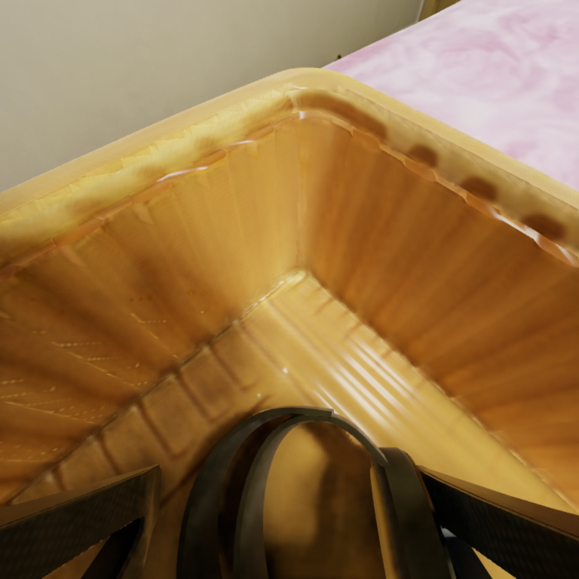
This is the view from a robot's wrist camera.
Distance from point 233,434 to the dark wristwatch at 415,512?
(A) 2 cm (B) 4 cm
B
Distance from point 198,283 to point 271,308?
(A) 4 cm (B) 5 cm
A
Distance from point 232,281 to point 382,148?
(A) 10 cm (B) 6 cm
B
